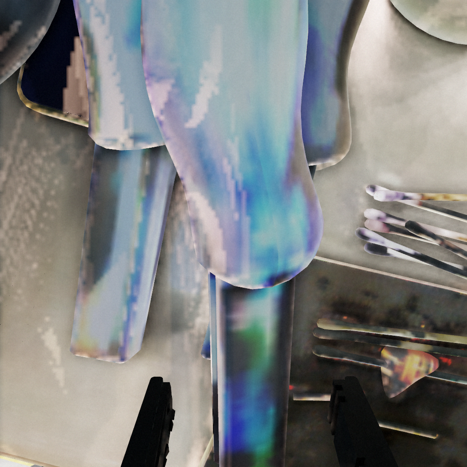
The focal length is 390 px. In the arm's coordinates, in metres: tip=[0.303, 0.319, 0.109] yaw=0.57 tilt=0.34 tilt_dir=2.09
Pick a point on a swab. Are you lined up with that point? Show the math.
Swab: at (437, 196)
Going straight down, the gripper lands at: (250, 375)
Offset right in the image ≈ 0.072 m
Offset up in the image ≈ 0.060 m
Image right, in the arm's axes = (cos(yaw), sin(yaw)) = (cos(0.57), sin(0.57)) = (0.842, 0.540)
Image up, in the arm's axes = (-sin(yaw), cos(yaw)) = (-0.540, 0.842)
Move = offset right × image right + offset up × image up = 0.072 × (0.842, 0.540) + 0.060 × (-0.540, 0.842) = (0.028, 0.089) m
Goal = tip + move = (0.303, 0.319) + (0.028, 0.089) = (0.331, 0.408) m
Length of the move = √(0.028² + 0.089²) = 0.093 m
Lined up (within 0.02 m)? 0.093 ≥ 0.02, so no
